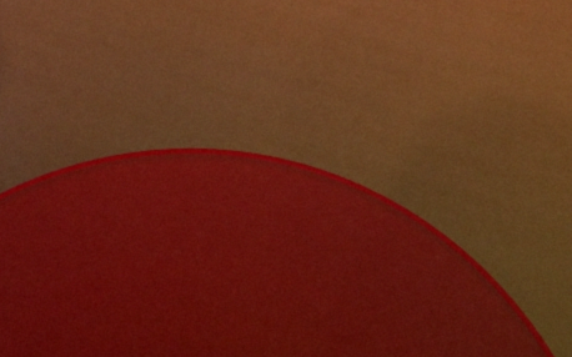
(1) Between the point at (426, 24) and the point at (416, 31), how far is it, in mm?
Solution: about 5 millimetres
(2) Roughly how far is the point at (417, 164) from the point at (481, 254) in the actual scene, in mm?
Solution: about 43 millimetres
(3) For this image, determine the depth of the point at (15, 45). (Unit: mm)
Solution: about 424 millimetres
(4) How much distance separates the camera from the point at (416, 31), in mm?
Solution: about 365 millimetres
